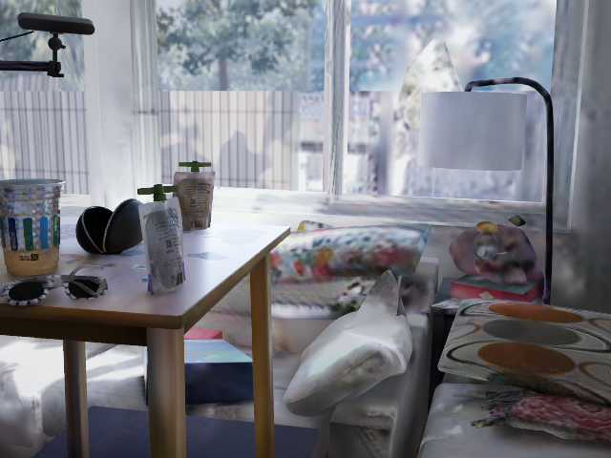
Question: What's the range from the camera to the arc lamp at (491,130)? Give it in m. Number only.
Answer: 2.0

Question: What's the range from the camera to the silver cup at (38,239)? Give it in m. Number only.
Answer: 0.8

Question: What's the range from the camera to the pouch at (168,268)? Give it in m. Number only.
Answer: 0.8

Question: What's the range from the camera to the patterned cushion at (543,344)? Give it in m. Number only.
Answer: 1.7

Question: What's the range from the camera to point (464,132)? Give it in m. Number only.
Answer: 2.0

